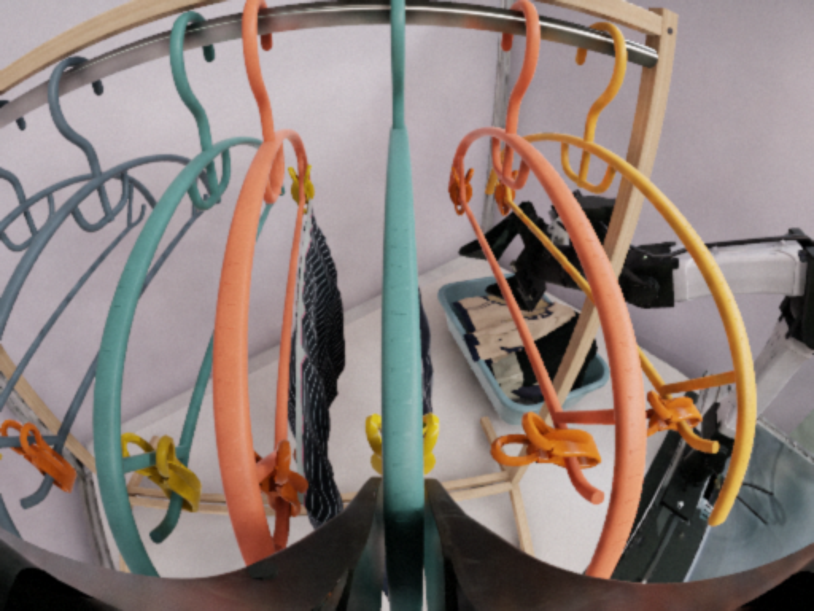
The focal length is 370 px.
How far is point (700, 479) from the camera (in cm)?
44.1
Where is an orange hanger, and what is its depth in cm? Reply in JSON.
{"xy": [240, 245], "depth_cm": 11.0}
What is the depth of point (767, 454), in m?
0.471
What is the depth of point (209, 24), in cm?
12.1
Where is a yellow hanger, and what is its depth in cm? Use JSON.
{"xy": [698, 250], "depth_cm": 11.6}
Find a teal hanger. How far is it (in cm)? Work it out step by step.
Position in the image: (403, 269)
Endpoints: (381, 305), (419, 305)
Size in the image = 419 - 381 = 38 px
True size: about 1.0 cm
Distance = focal length * true size / size in the image = 370 * 1.0 / 38 = 9.7 cm
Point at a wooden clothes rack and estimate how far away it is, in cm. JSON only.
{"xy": [655, 77], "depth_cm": 15.9}
